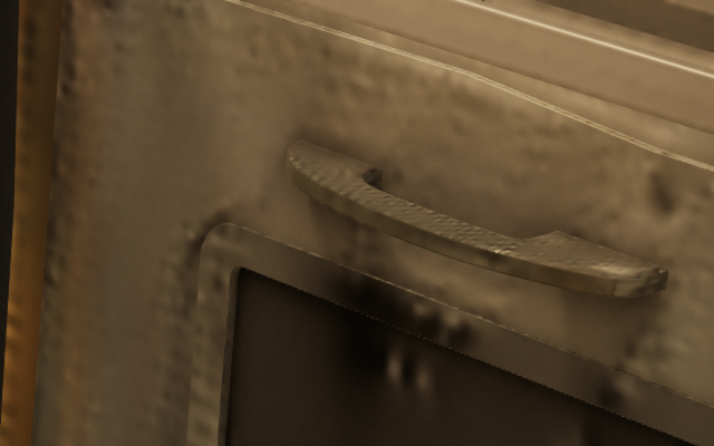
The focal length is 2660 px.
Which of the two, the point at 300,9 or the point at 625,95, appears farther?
the point at 300,9

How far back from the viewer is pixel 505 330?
740 millimetres

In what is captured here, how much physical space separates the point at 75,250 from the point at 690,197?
0.763ft

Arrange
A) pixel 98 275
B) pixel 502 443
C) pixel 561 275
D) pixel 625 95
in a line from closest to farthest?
pixel 625 95, pixel 561 275, pixel 502 443, pixel 98 275

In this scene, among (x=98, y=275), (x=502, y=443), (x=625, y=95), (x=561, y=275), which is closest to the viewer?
(x=625, y=95)

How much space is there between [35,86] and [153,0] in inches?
2.61

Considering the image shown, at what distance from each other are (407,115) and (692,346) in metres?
0.106

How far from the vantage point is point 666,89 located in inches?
11.56

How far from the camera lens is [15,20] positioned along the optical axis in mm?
1023

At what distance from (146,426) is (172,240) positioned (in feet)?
0.214

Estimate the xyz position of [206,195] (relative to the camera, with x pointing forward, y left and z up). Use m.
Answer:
(0.802, 0.045, 0.008)

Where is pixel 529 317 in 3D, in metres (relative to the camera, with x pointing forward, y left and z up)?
(0.735, -0.048, -0.026)

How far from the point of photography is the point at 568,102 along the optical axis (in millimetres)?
714

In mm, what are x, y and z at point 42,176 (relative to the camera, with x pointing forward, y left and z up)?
(851, 101, 15)

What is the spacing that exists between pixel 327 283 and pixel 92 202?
9.6 cm

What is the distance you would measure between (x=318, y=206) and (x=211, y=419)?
87mm

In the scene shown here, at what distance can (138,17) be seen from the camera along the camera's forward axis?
2.634ft

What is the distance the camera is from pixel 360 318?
2.551 feet

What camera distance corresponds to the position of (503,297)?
73.9 centimetres

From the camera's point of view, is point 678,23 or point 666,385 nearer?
point 678,23

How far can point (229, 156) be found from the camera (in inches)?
31.20

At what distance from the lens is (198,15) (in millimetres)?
787

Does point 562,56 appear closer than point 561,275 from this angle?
Yes
